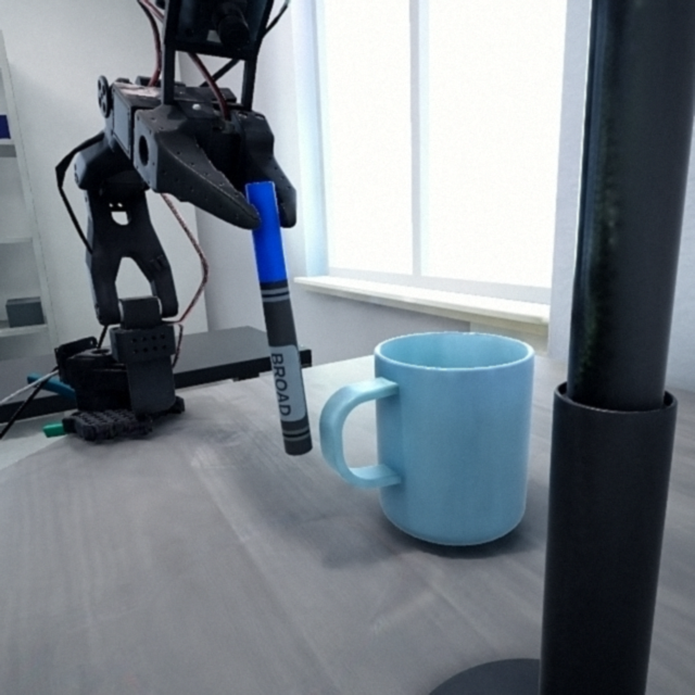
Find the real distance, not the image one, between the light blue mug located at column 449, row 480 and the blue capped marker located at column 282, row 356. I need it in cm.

11.4 cm.

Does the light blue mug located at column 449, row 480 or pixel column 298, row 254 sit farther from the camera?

Pixel column 298, row 254.

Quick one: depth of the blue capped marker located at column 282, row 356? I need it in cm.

24.8 cm.

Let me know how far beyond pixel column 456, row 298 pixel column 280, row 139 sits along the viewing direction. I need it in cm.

66.4 cm.

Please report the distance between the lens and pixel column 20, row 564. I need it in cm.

29.9 cm.

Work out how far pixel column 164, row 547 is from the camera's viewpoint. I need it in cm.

30.9 cm.

